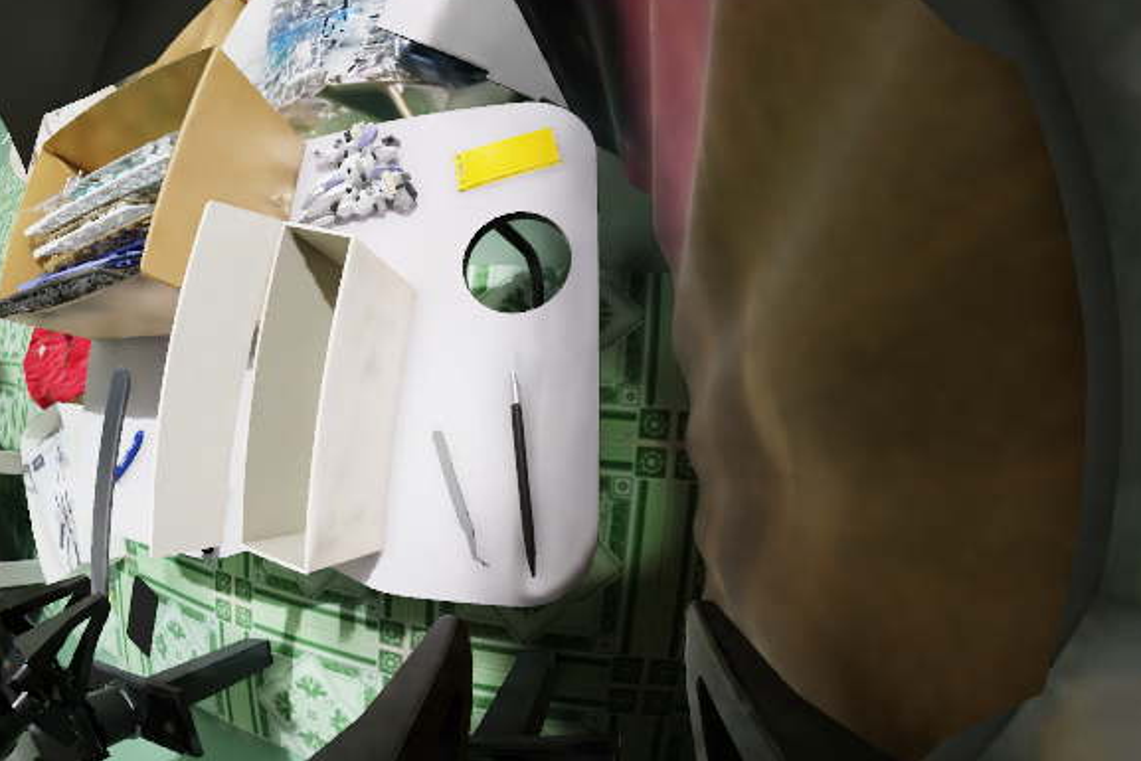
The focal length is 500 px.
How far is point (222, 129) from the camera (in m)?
0.286
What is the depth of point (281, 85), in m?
0.549
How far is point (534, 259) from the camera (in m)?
0.603
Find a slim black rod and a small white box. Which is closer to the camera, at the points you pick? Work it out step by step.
Slim black rod: at (528, 538), depth ≈ 33.2 cm
Small white box: at (341, 418), depth ≈ 28.1 cm
Depths: 28.1 < 33.2
Answer: small white box
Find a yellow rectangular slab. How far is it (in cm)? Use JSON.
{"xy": [489, 165], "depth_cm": 37.7}
